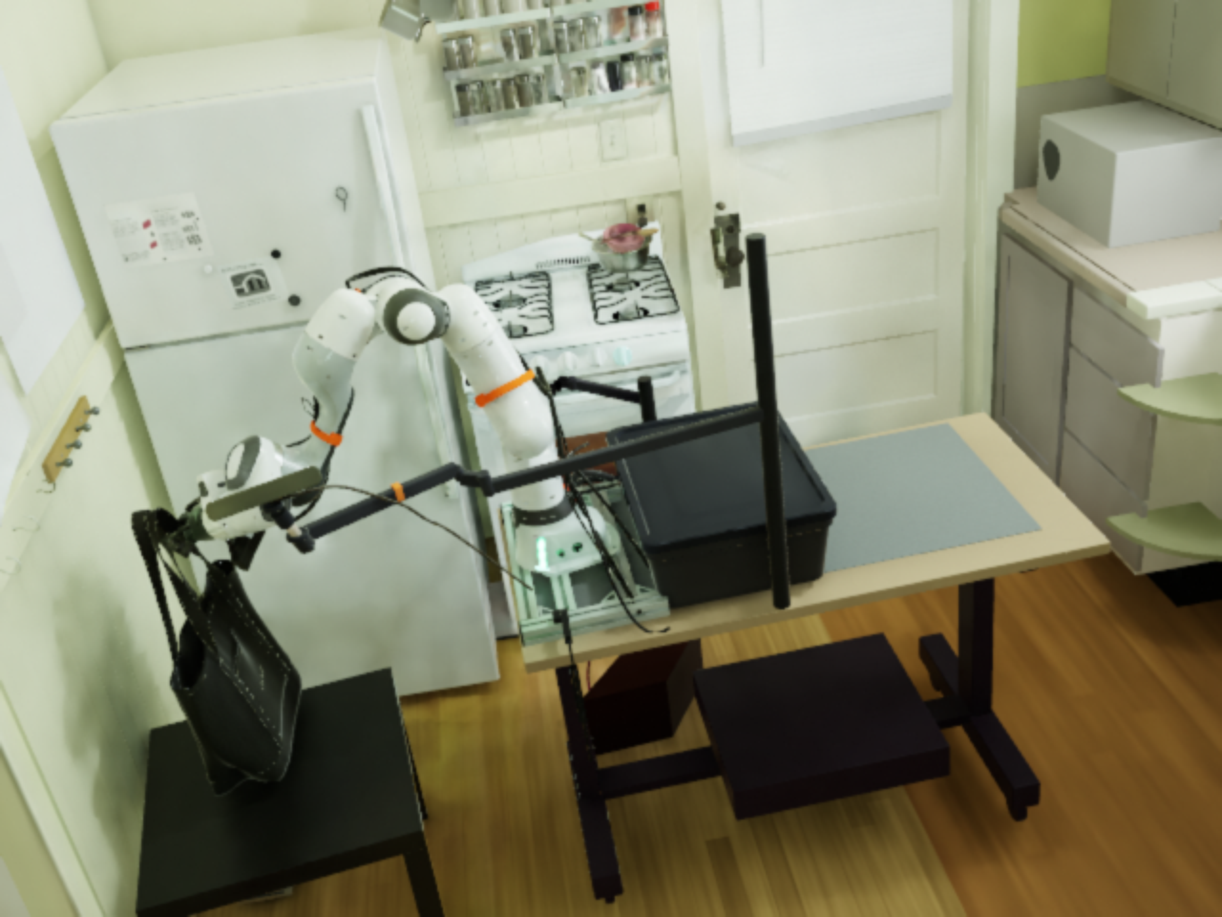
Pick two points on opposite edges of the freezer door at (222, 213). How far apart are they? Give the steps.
Real span ≈ 70.8 cm
Endpoints: (84, 235), (398, 187)
Apparent span = √((398 - 84)² + (235 - 187)²) = 318 px
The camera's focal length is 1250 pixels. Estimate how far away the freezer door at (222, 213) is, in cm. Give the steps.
Depth = focal length · real span / apparent span = 1250 · 70.8 / 318 = 278.3 cm
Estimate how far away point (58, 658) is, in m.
2.394
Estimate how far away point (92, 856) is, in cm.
240.0
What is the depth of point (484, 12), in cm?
345.0
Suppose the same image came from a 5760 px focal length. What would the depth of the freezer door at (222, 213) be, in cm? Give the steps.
Depth = focal length · real span / apparent span = 5760 · 70.8 / 318 = 1282.4 cm
